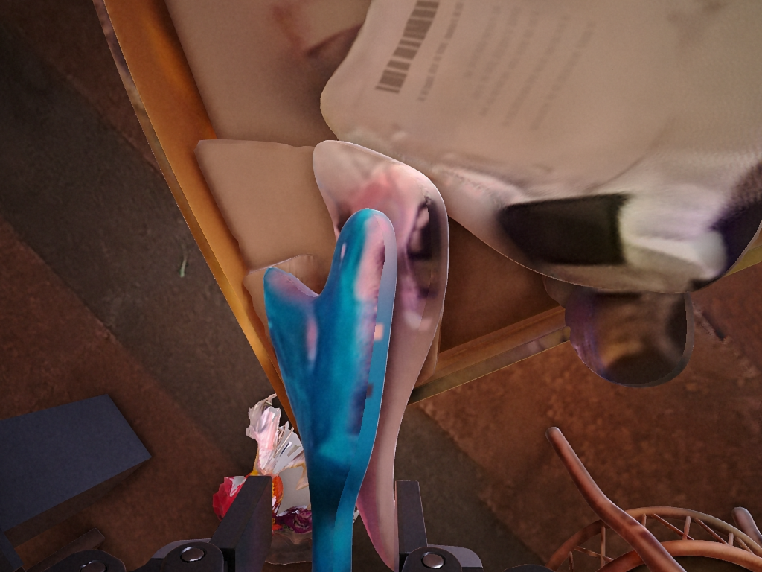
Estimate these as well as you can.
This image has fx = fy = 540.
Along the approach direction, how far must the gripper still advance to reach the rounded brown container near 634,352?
2.0cm

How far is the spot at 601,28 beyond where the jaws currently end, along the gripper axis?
3.7cm

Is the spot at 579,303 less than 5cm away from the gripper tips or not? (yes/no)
No

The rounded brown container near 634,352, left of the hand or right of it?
Right

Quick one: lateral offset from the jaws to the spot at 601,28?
Right 8.7cm

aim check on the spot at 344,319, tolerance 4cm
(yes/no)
No

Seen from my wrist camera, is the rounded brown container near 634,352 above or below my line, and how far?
Up 4.2cm

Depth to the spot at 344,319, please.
16.5cm

